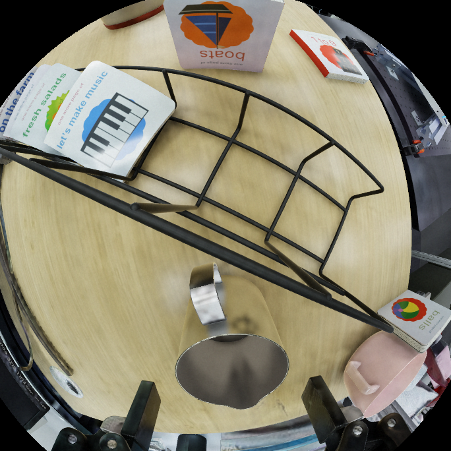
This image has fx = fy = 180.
What's the depth of the white booklet seen at x=324, y=74 in this frame (cm)?
Roughly 11.9 cm.
Which is closer to the end-of-arm tool, the dark green bottle seen at x=194, y=446 or the booklet seen at x=409, y=316?
That would be the booklet.
Is the surface at x=97, y=370 positioned less than 53 cm from the arm's fingertips?
Yes
